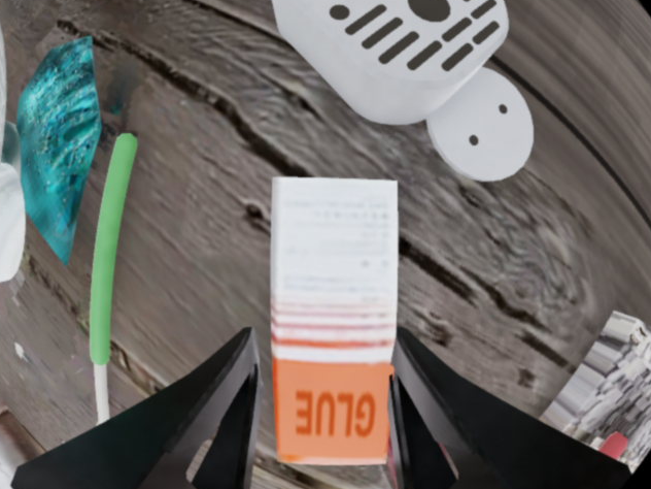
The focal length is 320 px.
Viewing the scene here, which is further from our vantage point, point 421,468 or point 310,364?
point 310,364

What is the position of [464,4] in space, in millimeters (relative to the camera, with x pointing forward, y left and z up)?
(72, -44, 75)

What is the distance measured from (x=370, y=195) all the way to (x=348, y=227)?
0.037ft

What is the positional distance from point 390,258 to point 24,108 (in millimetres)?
191

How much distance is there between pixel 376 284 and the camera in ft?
0.299

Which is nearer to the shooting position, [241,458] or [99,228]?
[241,458]

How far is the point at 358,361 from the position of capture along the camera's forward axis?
0.091m

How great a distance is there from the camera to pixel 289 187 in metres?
0.091

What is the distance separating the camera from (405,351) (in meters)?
0.080

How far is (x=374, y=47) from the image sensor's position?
7.4cm

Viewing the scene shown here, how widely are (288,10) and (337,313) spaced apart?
9.7 centimetres

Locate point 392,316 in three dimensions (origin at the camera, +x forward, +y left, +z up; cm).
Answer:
(9.1, -2.0, -2.1)

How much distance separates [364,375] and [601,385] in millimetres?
123

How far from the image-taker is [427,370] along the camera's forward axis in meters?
0.069

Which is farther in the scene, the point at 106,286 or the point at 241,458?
the point at 106,286

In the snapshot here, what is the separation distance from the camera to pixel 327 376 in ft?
0.301

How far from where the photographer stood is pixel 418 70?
7.5 centimetres

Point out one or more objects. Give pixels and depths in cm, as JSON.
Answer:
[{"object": "white vented cover", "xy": [357, 28], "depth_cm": 7.4}, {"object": "teal cloth", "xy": [70, 123], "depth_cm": 10.0}]
